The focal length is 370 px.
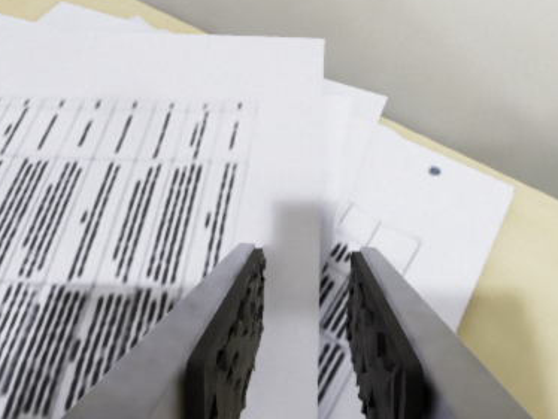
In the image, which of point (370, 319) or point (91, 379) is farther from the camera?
point (91, 379)

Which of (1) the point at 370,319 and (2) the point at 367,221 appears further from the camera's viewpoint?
(2) the point at 367,221

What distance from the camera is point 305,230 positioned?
14.2 centimetres

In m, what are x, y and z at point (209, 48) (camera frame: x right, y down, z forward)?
(-0.034, -0.083, 0.202)

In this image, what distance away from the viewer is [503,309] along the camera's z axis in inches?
5.42

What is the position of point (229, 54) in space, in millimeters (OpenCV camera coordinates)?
(-23, -79, 199)

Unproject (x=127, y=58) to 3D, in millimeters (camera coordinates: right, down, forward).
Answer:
(-74, -76, 201)

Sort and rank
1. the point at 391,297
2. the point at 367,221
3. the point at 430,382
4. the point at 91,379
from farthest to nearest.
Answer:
the point at 367,221
the point at 91,379
the point at 391,297
the point at 430,382

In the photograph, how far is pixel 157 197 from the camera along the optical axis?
15.5 cm

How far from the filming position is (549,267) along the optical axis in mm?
145

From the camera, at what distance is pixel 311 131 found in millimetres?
168

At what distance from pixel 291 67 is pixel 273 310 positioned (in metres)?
0.124

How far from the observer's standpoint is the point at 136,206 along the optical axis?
15.4cm

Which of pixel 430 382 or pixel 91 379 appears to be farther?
pixel 91 379

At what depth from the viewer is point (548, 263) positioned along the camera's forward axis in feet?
0.478

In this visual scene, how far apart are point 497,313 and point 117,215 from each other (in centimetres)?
15.5

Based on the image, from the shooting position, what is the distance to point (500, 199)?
15.9 centimetres

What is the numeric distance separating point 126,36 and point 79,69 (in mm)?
31

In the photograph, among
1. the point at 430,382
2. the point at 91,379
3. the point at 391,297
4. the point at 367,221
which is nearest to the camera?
the point at 430,382

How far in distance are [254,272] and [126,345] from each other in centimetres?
7.5

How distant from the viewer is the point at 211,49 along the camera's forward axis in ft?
0.660
